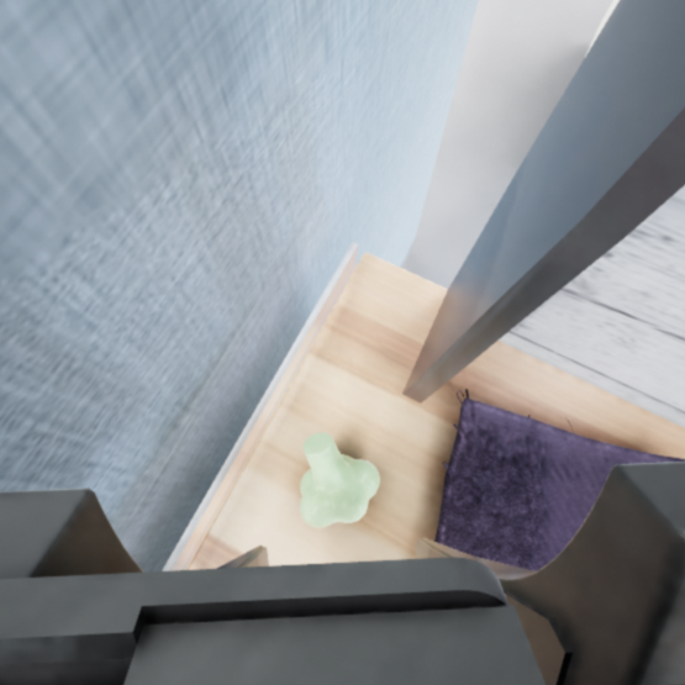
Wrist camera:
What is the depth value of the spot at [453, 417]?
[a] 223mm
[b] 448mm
[a] 223mm
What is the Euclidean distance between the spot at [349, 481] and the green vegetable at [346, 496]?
7mm
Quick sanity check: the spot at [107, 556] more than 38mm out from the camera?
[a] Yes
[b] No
[a] Yes
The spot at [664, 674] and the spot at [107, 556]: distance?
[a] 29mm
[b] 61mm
[b] 61mm
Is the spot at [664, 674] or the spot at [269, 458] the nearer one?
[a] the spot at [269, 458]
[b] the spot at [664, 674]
[b] the spot at [664, 674]
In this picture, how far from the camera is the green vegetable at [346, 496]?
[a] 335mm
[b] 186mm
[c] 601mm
[b] 186mm
